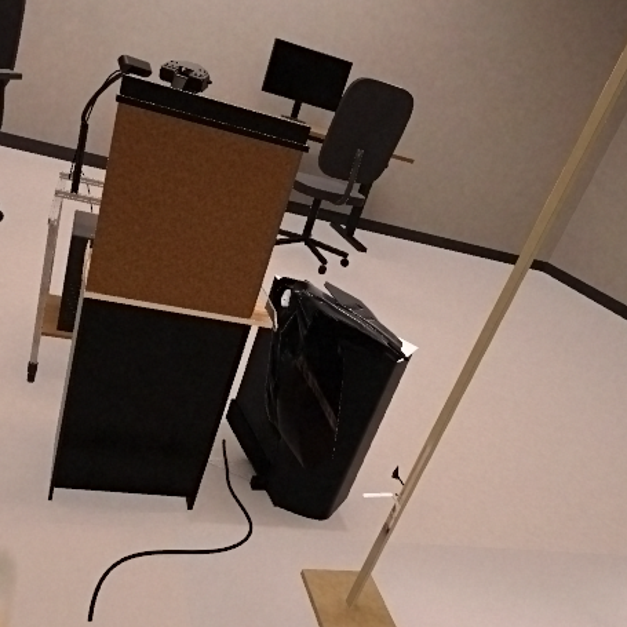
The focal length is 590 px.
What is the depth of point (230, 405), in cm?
185.9
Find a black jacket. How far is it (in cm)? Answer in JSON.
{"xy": [301, 334], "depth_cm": 145.0}
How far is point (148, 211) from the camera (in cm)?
109.6
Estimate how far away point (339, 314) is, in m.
1.35
